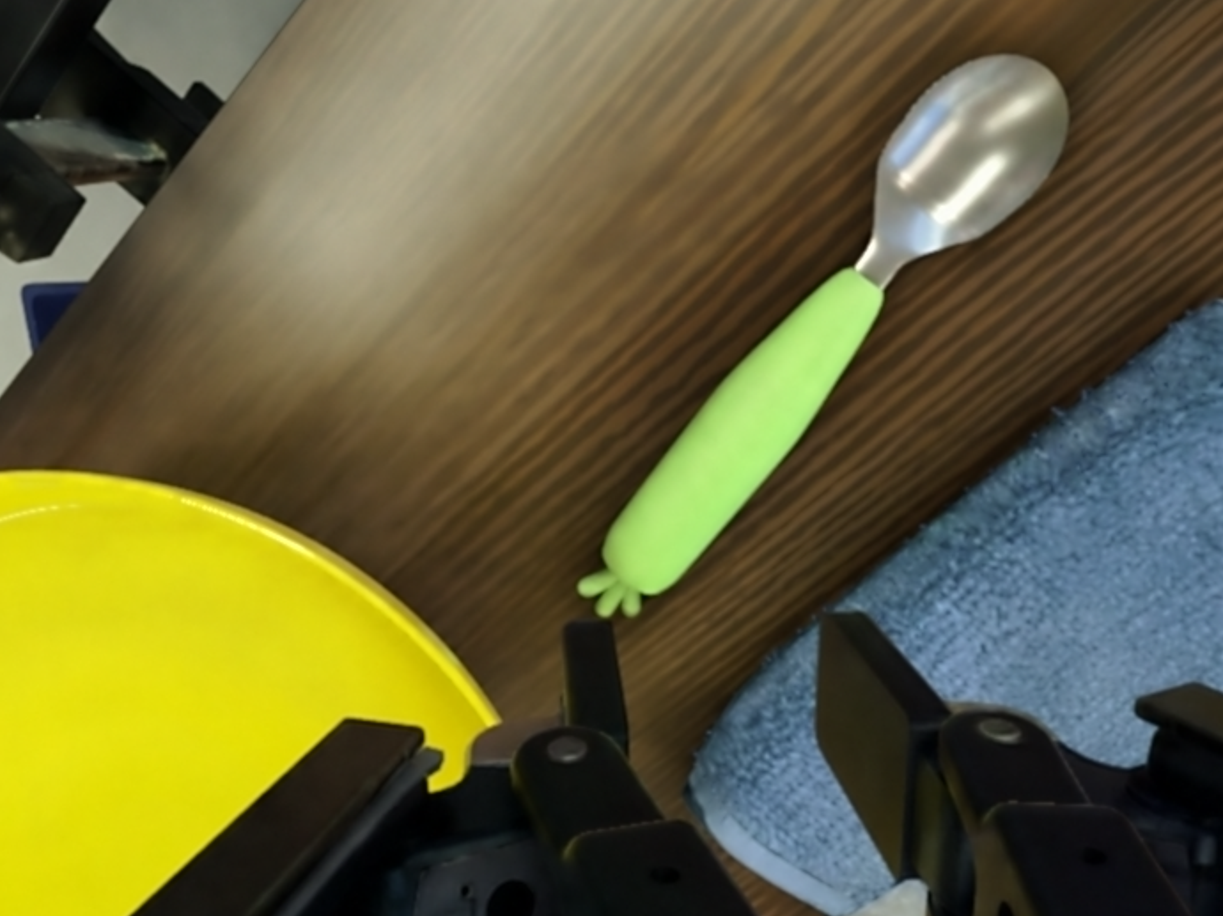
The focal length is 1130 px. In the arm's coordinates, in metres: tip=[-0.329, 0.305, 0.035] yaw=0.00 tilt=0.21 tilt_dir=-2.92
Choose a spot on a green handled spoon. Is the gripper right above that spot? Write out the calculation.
Green handled spoon: pixel (989, 123)
Spot straight below the gripper: (723, 485)
Offset right in the picture ≈ 0.053 m
Offset up in the picture ≈ 0.077 m
Picture right, in the arm's axes = (cos(yaw), sin(yaw)) = (cos(0.00), sin(0.00)) = (1.000, 0.000)
Picture up, in the arm's axes = (-sin(yaw), cos(yaw)) = (0.000, 1.000)
Move = offset right × picture right + offset up × picture up = 0.053 × (1.000, 0.000) + 0.077 × (0.000, 1.000) = (0.053, 0.077) m
Goal = tip + move = (-0.329, 0.305) + (0.053, 0.077) = (-0.276, 0.382) m
Distance to move = √(0.053² + 0.077²) = 0.093 m
Lined up (within 0.02 m)? 0.093 ≥ 0.02, so no
